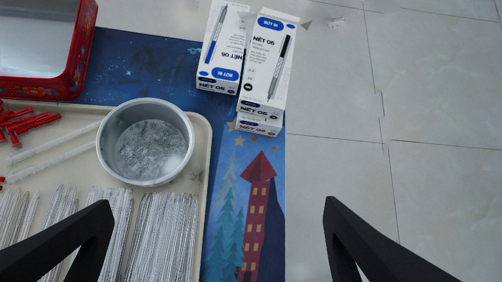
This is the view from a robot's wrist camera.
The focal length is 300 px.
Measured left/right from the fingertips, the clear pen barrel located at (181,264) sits 2.7 inches left.
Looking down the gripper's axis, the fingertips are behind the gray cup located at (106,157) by 8.2 inches.
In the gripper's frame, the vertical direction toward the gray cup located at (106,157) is down.
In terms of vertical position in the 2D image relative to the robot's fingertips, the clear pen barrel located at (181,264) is further down.
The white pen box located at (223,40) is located 15.5 inches from the end effector's fingertips.
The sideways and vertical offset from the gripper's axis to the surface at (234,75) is 0.4 inches left and 2.3 inches down.
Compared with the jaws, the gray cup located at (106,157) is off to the left.
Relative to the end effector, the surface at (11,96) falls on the left.
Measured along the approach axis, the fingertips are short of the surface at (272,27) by 15.0 inches.
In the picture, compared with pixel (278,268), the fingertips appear higher.
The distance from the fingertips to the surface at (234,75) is 13.9 inches.
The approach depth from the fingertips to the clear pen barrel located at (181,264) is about 5.5 inches.
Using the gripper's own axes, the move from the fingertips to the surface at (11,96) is 12.4 inches left, 2.7 inches down and 11.6 inches forward.
